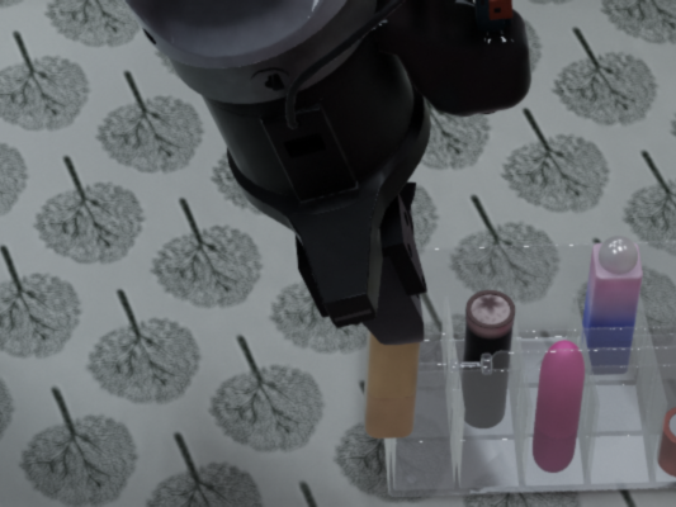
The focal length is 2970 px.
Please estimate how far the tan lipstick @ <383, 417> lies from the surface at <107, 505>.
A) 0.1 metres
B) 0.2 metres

B)

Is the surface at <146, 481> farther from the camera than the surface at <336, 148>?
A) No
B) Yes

B)

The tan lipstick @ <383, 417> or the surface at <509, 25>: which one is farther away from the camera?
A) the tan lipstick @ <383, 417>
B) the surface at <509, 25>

A)

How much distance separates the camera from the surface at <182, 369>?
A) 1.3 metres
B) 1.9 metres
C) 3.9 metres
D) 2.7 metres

A)

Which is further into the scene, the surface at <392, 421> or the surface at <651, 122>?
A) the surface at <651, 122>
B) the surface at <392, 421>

A)

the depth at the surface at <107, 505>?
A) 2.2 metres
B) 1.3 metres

B)

